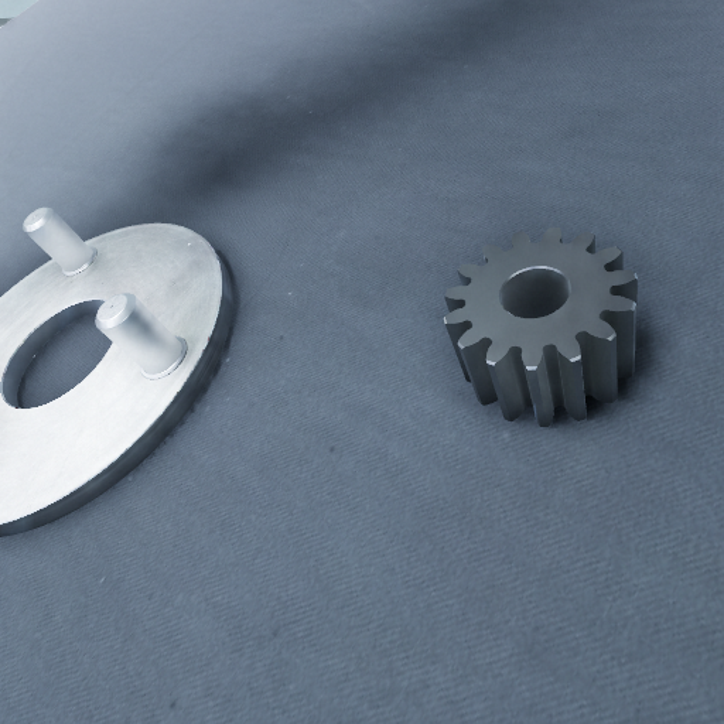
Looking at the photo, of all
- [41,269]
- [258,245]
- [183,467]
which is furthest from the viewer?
[41,269]

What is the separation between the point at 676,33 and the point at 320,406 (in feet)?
0.624

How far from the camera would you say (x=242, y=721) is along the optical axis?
0.121 m

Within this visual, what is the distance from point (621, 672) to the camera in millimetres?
103

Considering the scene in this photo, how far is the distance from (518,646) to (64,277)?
22.7 centimetres

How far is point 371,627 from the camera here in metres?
0.123

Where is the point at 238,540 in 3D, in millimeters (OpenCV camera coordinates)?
(-32, 46, 147)

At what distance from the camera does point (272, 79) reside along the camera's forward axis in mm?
312

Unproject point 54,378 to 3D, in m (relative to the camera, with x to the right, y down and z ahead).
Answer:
(-0.118, 0.006, 0.218)

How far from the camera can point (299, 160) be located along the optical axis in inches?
9.86

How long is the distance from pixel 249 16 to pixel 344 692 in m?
0.413

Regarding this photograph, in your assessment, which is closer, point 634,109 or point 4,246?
point 634,109

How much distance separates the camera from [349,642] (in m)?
0.123

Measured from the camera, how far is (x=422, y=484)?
13.8cm

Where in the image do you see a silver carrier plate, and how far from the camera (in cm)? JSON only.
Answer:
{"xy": [152, 374], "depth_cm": 18.5}

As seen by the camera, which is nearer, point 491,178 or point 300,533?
point 300,533

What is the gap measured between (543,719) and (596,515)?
1.58 inches

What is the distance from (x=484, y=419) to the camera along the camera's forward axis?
14.3cm
